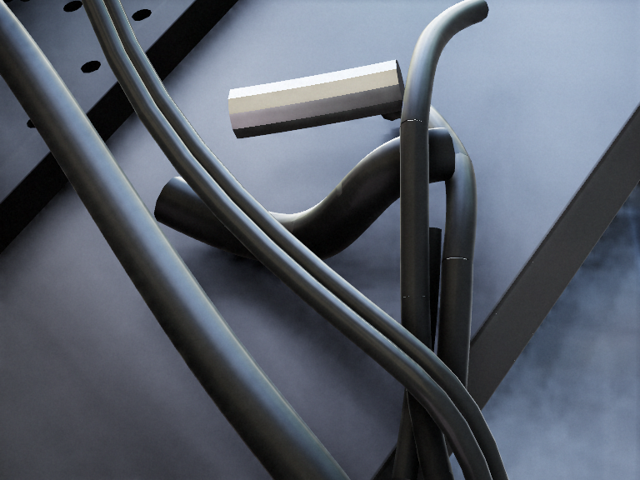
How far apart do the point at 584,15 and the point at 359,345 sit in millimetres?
157

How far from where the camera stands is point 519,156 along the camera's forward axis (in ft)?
1.693

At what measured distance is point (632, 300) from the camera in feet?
5.531

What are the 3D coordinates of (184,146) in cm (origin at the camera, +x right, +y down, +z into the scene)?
(-3.2, -2.2, 48.7)

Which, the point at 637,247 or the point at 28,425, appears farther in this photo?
the point at 637,247

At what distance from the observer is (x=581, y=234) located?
504mm

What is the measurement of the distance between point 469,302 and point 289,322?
5.6cm

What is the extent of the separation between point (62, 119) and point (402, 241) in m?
0.103

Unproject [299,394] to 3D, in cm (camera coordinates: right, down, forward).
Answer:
(-0.5, 3.5, 46.8)

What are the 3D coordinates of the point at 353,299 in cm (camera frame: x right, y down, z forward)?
(0.7, 1.3, 44.6)

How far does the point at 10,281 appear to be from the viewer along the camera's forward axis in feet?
1.732

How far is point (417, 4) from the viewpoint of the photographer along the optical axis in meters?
0.582

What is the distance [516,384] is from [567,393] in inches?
1.73

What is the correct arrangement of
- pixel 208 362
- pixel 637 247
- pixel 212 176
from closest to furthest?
pixel 208 362, pixel 212 176, pixel 637 247

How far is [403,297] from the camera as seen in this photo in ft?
1.470

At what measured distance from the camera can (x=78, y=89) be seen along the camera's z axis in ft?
1.863

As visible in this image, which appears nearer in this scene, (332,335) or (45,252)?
(332,335)

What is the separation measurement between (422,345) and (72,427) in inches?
3.61

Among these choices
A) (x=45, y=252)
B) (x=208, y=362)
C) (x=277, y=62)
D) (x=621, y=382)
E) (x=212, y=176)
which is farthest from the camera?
(x=621, y=382)

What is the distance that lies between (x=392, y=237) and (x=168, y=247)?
63mm

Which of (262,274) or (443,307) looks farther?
(262,274)

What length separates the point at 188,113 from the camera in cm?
56.7

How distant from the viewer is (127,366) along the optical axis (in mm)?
490
